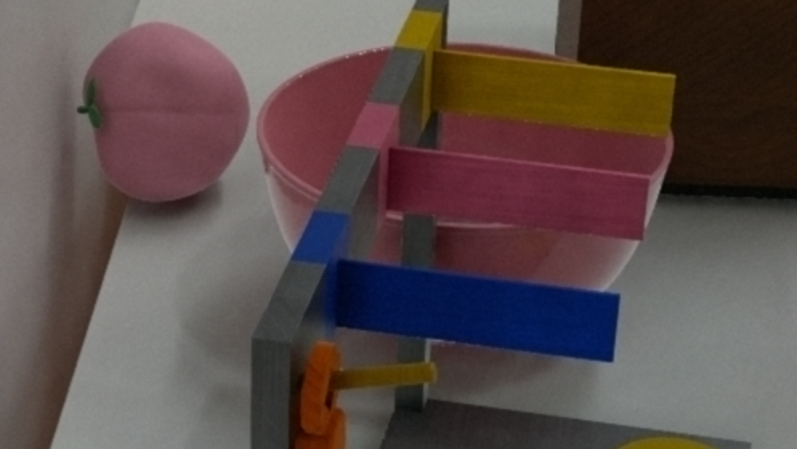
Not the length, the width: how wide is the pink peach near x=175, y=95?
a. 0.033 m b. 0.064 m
b
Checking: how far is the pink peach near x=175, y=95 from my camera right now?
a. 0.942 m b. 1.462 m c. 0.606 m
a
